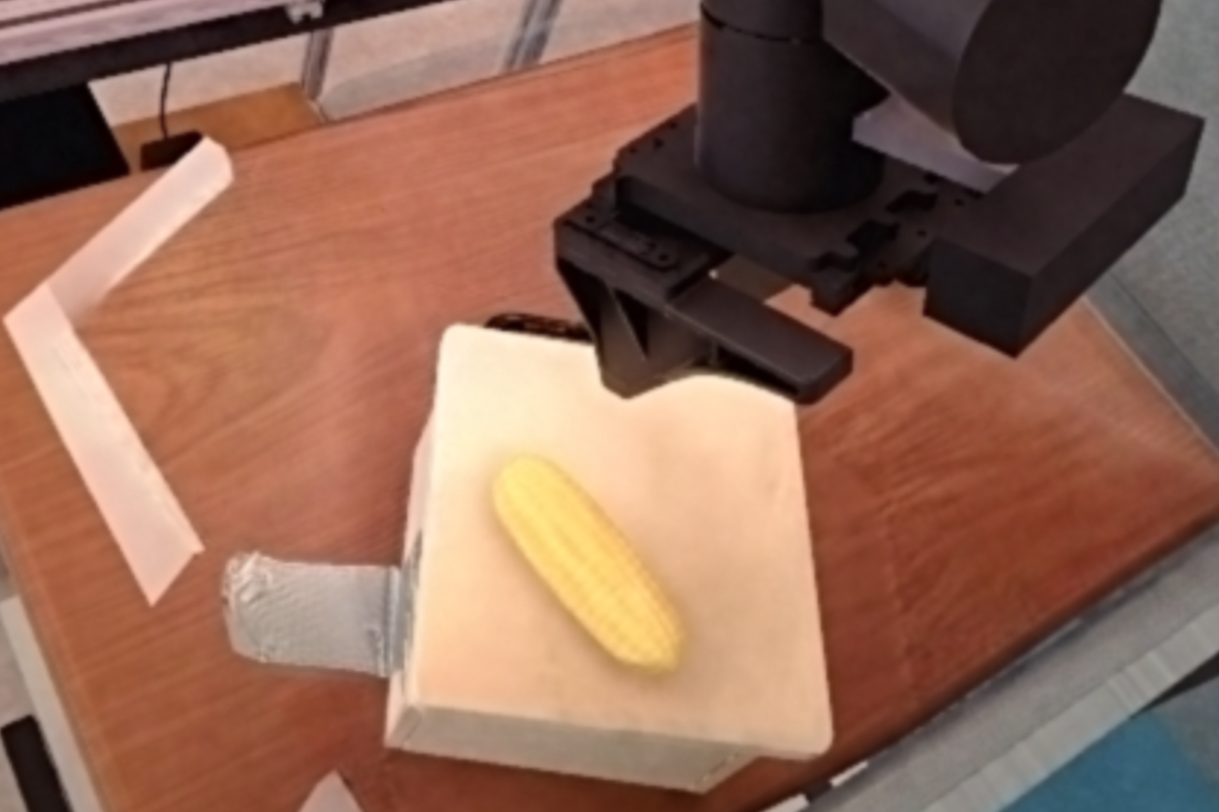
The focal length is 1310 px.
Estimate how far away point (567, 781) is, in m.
0.531
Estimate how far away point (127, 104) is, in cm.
153.2
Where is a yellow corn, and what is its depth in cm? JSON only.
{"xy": [528, 505], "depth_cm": 45.5}
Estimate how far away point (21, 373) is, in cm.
57.9
